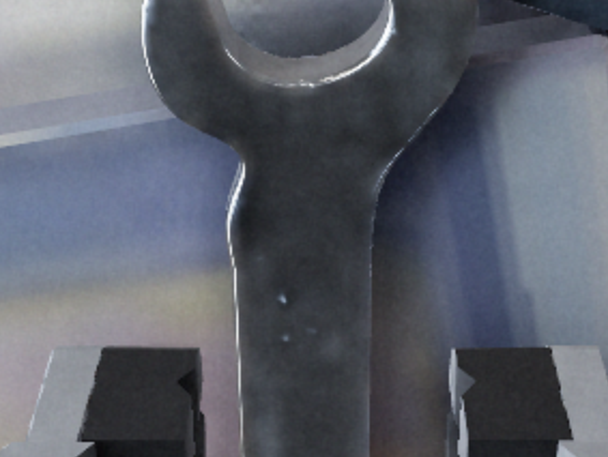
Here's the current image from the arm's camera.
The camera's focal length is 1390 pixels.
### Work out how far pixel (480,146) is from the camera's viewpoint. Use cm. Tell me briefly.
The range from the camera to pixel (480,146) is 15.6 centimeters.

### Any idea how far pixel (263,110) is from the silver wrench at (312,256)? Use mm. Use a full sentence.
The distance separating pixel (263,110) and the silver wrench at (312,256) is roughly 20 millimeters.

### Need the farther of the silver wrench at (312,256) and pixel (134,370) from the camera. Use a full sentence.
From the camera's viewpoint, the farther of the silver wrench at (312,256) and pixel (134,370) is the silver wrench at (312,256).

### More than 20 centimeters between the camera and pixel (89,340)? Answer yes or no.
No.

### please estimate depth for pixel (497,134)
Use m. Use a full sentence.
From the viewpoint of this photo, pixel (497,134) is 0.155 meters away.

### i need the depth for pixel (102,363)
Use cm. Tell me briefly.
In camera coordinates, pixel (102,363) has a depth of 13.6 centimeters.

